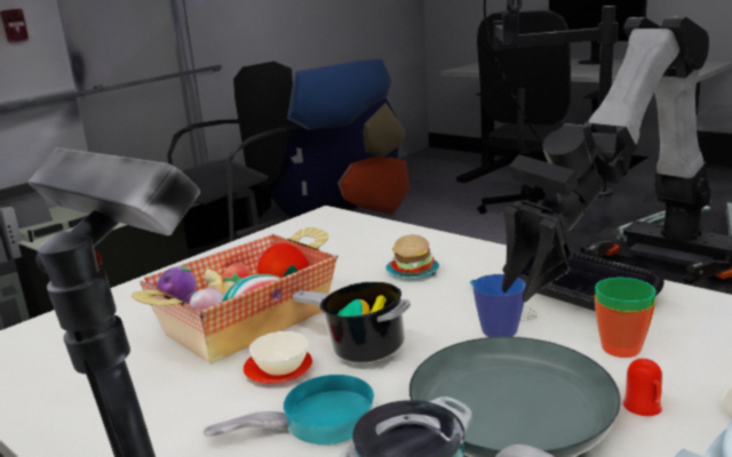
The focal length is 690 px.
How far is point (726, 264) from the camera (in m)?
1.202
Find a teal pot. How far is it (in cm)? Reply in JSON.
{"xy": [464, 419], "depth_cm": 71.0}
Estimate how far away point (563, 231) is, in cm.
94.3
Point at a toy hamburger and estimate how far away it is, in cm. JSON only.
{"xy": [411, 254], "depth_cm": 123.1}
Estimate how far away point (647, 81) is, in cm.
103.9
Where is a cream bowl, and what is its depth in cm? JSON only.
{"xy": [267, 347], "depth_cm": 99.6}
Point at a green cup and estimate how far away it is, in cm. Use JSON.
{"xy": [643, 293], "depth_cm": 95.9}
